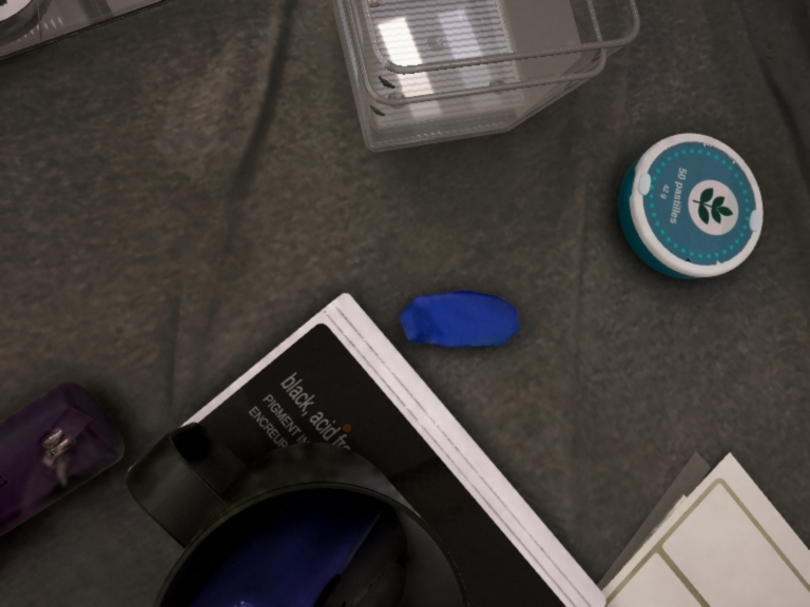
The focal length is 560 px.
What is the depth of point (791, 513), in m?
0.30
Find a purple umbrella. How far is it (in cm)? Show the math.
Location: (66, 436)
Edge pixels: (14, 412), (66, 494)
Size in the image = √((66 − 14)² + (494 − 412)²) = 97 px
Real size ≈ 3.8 cm
Distance from the camera = focal length × real size ÷ size in the image = 560 × 3.8 ÷ 97 = 21.9 cm
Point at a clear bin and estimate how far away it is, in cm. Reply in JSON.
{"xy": [397, 126], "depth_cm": 23.9}
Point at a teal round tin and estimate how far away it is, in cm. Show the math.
Location: (699, 187)
Edge pixels: (690, 134), (690, 279)
Size in the image = 279 − 134 = 145 px
Real size ≈ 7.8 cm
Distance from the camera = focal length × real size ÷ size in the image = 560 × 7.8 ÷ 145 = 30.1 cm
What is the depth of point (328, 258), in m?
0.28
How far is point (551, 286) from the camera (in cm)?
29.2
